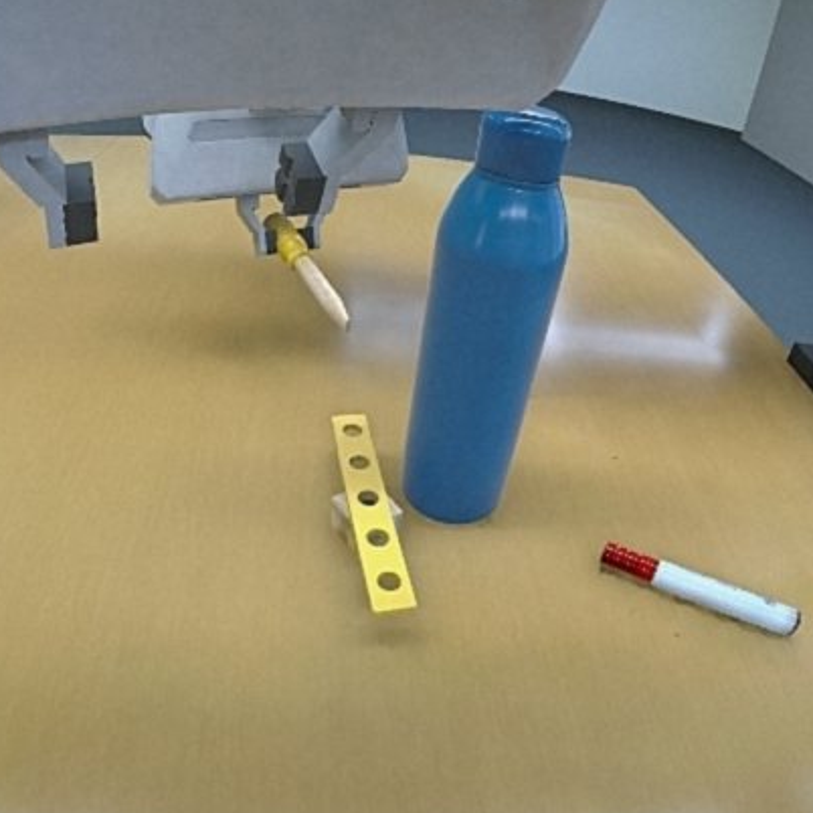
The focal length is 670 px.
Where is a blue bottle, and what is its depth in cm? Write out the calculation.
Pixel: (449, 476)
Endpoints: (421, 336), (539, 359)
Size in the image = √((539 − 421)² + (359 − 336)²) = 120 px
True size ≈ 6.4 cm
Distance = focal length × true size ÷ size in the image = 670 × 6.4 ÷ 120 = 35.7 cm
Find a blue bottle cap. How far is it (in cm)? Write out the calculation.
Pixel: (500, 148)
Endpoints: (479, 135), (567, 150)
Size in the image = √((567 − 479)² + (150 − 135)²) = 89 px
True size ≈ 4.2 cm
Distance = focal length × true size ÷ size in the image = 670 × 4.2 ÷ 89 = 31.6 cm
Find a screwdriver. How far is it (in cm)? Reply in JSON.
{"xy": [296, 255], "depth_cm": 44.9}
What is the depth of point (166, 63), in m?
0.120
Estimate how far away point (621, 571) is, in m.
0.393
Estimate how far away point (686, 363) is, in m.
0.636
